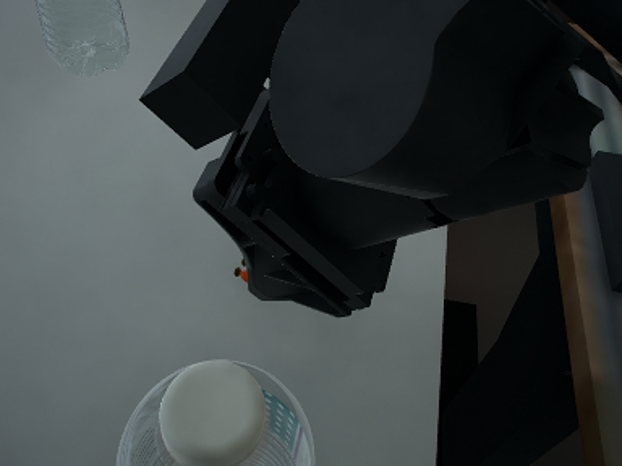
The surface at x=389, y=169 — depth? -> 0.156 m.
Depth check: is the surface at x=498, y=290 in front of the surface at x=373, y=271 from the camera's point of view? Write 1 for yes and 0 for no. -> 0
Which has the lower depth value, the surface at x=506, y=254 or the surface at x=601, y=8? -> The surface at x=601, y=8.
